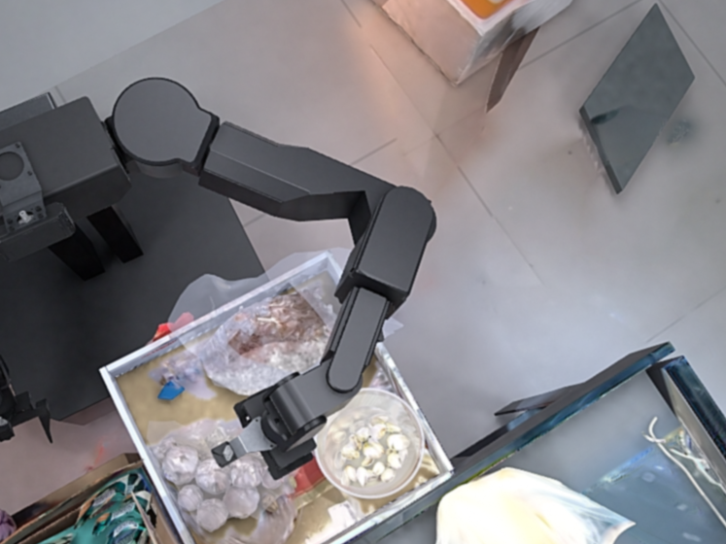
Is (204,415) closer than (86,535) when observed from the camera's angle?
No

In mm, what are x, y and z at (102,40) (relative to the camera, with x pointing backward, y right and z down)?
(-2136, -731, -650)

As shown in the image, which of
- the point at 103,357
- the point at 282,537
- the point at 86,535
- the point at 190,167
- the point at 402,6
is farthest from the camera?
the point at 402,6

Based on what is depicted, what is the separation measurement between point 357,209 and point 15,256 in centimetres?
47.1

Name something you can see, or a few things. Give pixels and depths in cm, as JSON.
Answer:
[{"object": "dark grey slab", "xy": [642, 81], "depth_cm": 216.8}, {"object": "white box", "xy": [421, 22], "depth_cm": 211.8}, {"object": "clear tub", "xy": [398, 438], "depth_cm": 116.2}, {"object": "tray", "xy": [177, 517], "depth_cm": 112.7}]

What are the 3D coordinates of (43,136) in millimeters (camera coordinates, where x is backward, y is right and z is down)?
(-1000, -422, -179)

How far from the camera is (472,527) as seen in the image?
1.117 m

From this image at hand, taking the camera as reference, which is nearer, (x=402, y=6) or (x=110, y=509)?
(x=110, y=509)

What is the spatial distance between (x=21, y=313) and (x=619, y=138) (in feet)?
5.212

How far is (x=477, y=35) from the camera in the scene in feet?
6.415

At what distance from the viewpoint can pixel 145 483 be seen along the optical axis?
1.157 m

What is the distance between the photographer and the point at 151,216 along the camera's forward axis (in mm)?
1764

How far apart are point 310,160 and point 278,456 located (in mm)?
412

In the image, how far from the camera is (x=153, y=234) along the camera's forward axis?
1754mm

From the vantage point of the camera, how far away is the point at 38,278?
1703 mm

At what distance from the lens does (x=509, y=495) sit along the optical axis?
3.722 feet

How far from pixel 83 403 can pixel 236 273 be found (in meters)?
0.439

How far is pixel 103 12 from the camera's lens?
7.079 ft
